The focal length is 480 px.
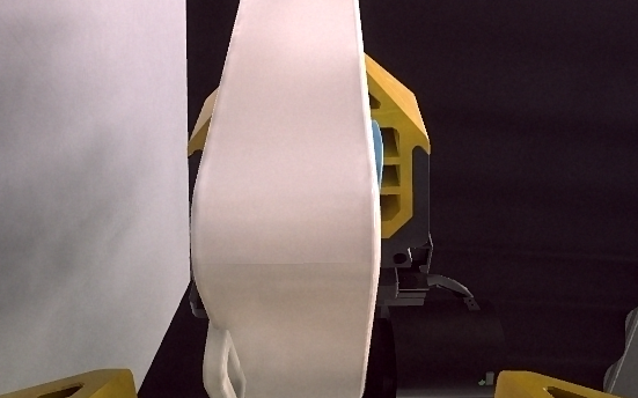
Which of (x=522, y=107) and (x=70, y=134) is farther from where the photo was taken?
(x=522, y=107)

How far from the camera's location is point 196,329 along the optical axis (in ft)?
5.135

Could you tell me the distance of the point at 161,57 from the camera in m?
0.442

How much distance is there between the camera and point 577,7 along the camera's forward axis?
122.0 cm

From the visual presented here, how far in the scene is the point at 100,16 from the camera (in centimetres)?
30.6

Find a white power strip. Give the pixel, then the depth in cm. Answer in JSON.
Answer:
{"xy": [266, 286], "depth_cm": 7.0}

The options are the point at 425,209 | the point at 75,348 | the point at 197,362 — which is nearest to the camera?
the point at 425,209

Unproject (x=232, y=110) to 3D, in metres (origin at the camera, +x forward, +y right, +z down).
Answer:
(0.082, -0.015, -0.015)

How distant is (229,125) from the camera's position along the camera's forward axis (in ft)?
0.260

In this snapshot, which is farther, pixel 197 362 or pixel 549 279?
pixel 197 362

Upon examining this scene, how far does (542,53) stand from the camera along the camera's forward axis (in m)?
1.297

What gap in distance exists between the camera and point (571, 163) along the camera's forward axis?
139.5 cm

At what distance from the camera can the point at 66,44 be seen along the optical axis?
0.870ft

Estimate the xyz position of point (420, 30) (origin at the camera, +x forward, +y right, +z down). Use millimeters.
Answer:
(1260, 267, -442)

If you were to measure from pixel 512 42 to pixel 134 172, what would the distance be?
3.857 feet

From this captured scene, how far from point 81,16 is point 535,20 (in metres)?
1.233

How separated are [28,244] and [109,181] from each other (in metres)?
0.105
